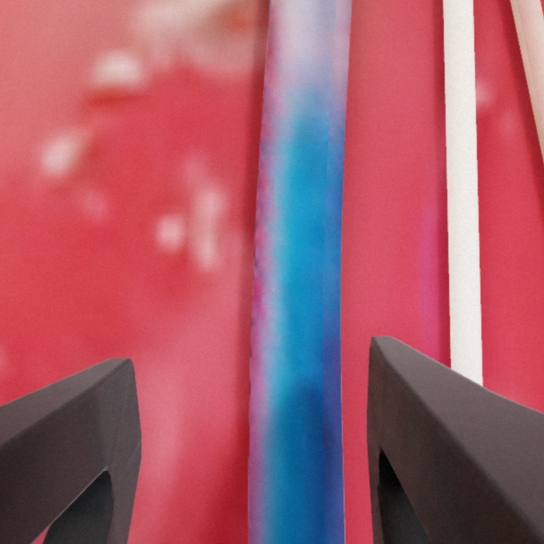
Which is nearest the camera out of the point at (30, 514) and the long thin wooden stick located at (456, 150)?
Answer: The point at (30, 514)
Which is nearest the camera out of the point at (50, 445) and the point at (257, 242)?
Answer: The point at (50, 445)
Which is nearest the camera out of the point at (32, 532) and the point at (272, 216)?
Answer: The point at (32, 532)
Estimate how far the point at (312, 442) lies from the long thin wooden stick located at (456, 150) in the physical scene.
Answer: Approximately 0.049 metres
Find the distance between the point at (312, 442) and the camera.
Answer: Approximately 0.112 metres
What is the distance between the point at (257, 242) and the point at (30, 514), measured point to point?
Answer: Approximately 0.060 metres
